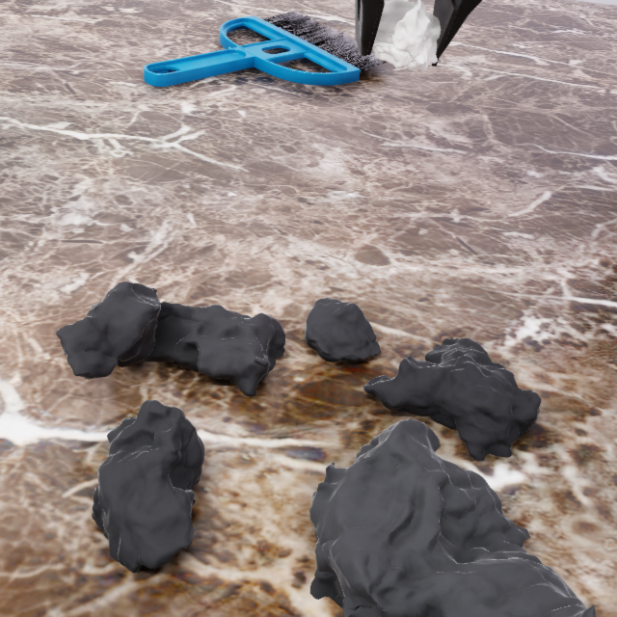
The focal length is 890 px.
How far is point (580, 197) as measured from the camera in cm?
47.3

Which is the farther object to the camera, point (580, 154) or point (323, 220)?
point (580, 154)

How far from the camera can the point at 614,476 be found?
0.993ft

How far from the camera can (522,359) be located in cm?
35.1

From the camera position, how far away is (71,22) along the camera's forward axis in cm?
59.3

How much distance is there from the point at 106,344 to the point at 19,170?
0.178 metres

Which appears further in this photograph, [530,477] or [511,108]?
[511,108]

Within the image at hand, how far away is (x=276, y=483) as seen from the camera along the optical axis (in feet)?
0.925

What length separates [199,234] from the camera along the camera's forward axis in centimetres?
39.7

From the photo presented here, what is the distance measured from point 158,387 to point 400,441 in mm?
94

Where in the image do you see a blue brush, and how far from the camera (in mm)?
(325, 50), 588 mm

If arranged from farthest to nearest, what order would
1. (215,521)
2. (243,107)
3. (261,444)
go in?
1. (243,107)
2. (261,444)
3. (215,521)

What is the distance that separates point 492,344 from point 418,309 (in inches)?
1.34

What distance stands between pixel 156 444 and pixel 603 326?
0.208 metres

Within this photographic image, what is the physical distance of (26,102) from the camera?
1.594 feet

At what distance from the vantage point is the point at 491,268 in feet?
1.323

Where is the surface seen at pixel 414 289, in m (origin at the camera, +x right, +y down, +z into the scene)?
(0.046, -0.008, 0.382)

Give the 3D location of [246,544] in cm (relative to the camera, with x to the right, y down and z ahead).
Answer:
(-1.8, 7.0, 26.1)
